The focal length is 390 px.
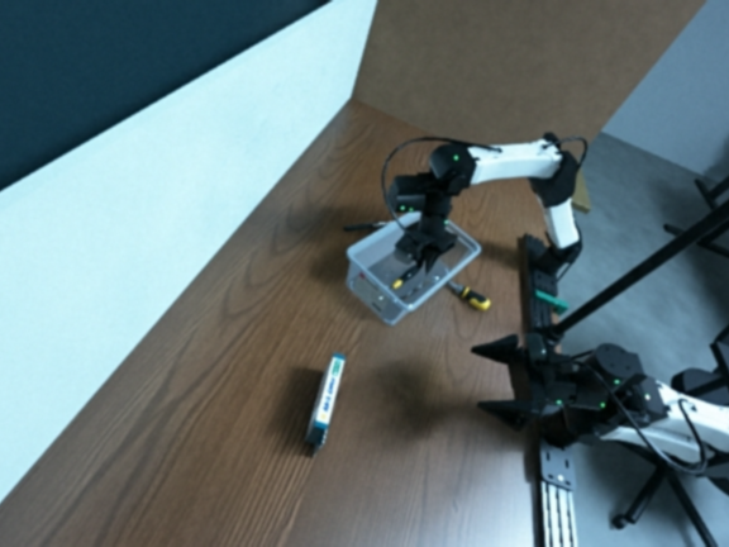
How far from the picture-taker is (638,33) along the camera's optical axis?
111.7 cm

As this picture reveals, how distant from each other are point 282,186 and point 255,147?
24.3 centimetres

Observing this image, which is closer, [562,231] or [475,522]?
[475,522]

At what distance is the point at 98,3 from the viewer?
530 mm

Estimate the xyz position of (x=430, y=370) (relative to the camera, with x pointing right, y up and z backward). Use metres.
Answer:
(0.139, -0.203, -0.824)

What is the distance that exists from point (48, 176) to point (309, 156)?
2.788 ft

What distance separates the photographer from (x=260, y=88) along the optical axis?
0.715 meters

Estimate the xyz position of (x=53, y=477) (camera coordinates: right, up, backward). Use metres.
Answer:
(-0.424, -0.279, -0.538)

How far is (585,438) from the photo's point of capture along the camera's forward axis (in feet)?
2.220

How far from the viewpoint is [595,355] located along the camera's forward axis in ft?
1.904

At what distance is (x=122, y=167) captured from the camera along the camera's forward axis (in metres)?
0.458

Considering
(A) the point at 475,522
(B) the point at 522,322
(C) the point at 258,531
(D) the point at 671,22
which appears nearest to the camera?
(C) the point at 258,531

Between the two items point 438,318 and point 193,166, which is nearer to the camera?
point 193,166

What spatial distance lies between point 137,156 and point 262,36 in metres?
0.767

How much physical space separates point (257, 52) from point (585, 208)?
133.7cm

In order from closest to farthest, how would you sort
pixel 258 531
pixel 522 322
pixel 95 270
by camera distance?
pixel 95 270 → pixel 258 531 → pixel 522 322

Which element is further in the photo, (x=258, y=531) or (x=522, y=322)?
(x=522, y=322)

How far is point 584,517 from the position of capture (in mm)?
1497

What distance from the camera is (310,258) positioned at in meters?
0.921

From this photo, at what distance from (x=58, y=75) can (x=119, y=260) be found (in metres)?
0.252

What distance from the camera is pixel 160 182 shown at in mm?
543

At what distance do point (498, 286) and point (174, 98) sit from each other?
2.793 ft

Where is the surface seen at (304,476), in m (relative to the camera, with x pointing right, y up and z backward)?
(-0.096, -0.324, -0.629)
